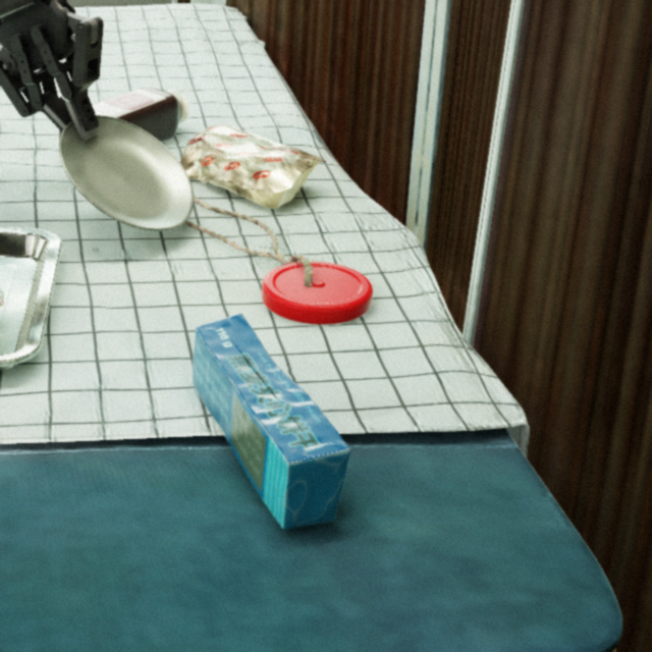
- How far apart are the blue cookie box seen at (312, 448) and the plate seen at (132, 176) in real space, point to point?
- approx 1.6 ft
- Can you tell if the silver package seen at (261, 176) is more than 2 ft away from the camera? Answer yes or no.
- Yes.
- Depth of the blue cookie box seen at (312, 448) from the viewer?
- Maybe 3.2 ft.
- What's the range from the camera to the plate seen at (132, 176)?
- The plate seen at (132, 176) sits about 4.6 ft away.
- please estimate depth for the red disc seen at (323, 304)
- It's roughly 4.1 ft from the lens.
- How far is point (189, 628) from where the picture was taken?
- Depth: 3.0 ft.
- Point (221, 371) — depth?
- 3.6 ft or so.
- What is the depth value of point (134, 171)?
- Approximately 4.6 ft.
